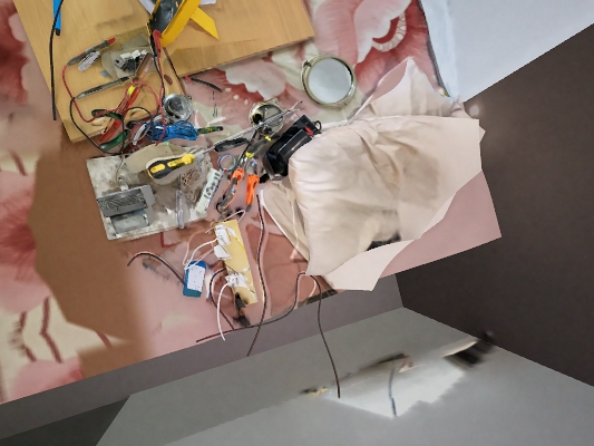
Please tell me the depth of the wooden board at [84, 31] as seen from the camera.
Estimated at 620 mm.

Please tell me the depth of the yellow multimeter at [166, 29] as seen from the camera.
Estimated at 610 mm.

Please tell me the depth of the grey metal box at [127, 222] as seen from the camera.
Estimated at 554 mm.

Please tell me the depth of the off-white tile at [106, 172] as seen from the camera.
Estimated at 613 mm.

Please tell me the depth of the round mirror at [324, 89] as seen from the camera.
Estimated at 771 mm.

